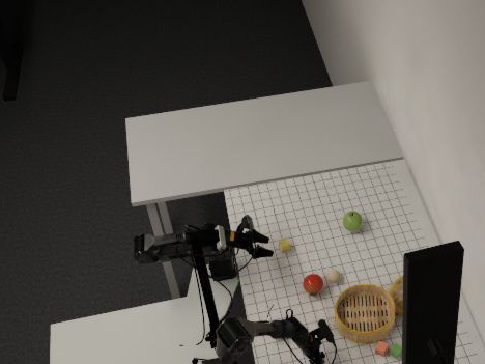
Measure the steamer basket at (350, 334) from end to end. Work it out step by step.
Actual size: about 21.7 cm
Opposite edges: (334, 314), (394, 314)
Apparent size = 394 - 334 = 60 px
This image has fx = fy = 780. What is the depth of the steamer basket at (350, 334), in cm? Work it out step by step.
Depth = focal length * actual size / apparent size = 780 * 21.7 / 60 = 282.1 cm
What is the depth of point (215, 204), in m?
4.298
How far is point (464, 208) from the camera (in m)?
2.712
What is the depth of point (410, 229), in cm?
314.4
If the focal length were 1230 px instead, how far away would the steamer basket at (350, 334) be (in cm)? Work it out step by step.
Depth = focal length * actual size / apparent size = 1230 * 21.7 / 60 = 444.9 cm
